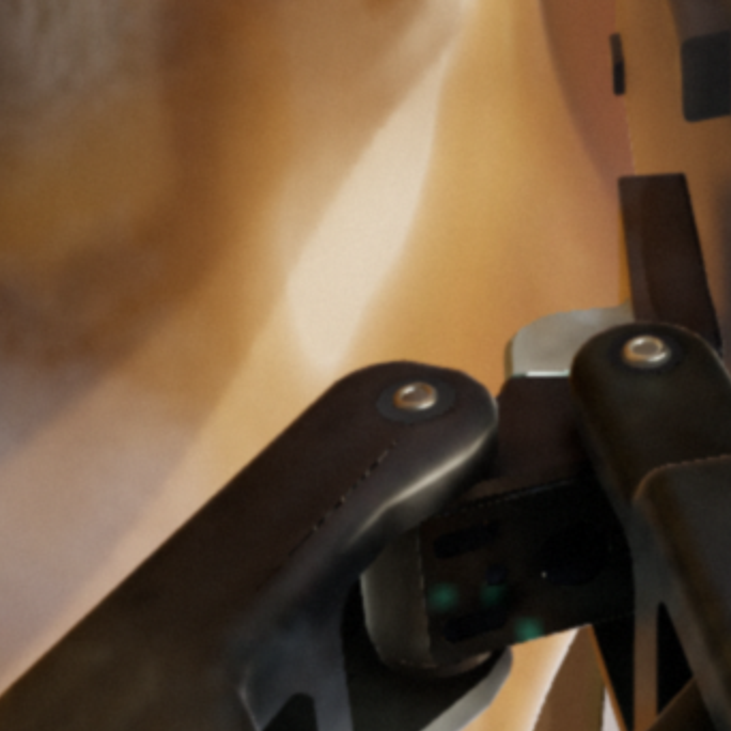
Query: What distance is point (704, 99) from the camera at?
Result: 13.9 cm
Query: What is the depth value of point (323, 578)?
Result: 10.6 cm
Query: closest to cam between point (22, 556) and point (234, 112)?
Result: Point (22, 556)
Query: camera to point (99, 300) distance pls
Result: 22.9 cm
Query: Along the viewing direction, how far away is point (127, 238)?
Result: 23.5 cm
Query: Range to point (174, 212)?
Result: 24.9 cm
